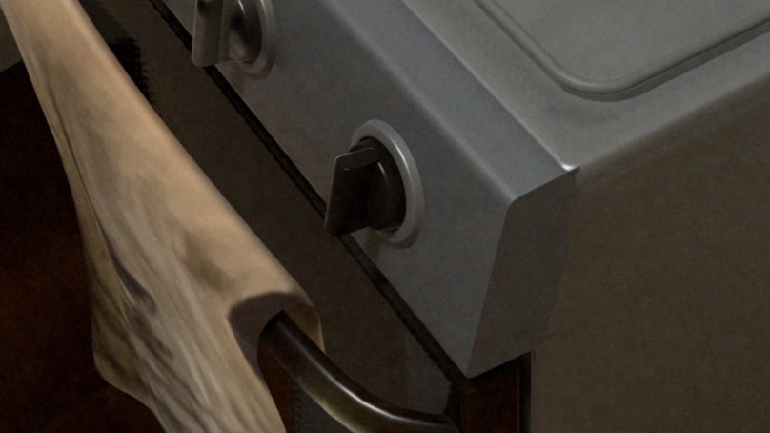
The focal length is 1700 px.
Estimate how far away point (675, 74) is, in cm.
66.1
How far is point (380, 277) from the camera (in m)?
0.740
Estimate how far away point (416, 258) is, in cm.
68.8
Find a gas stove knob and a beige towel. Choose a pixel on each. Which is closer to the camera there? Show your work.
Gas stove knob: at (236, 13), depth ≈ 74.7 cm
Beige towel: at (148, 195), depth ≈ 82.2 cm
Compare the depths: 74.7 < 82.2
Closer to the camera: gas stove knob
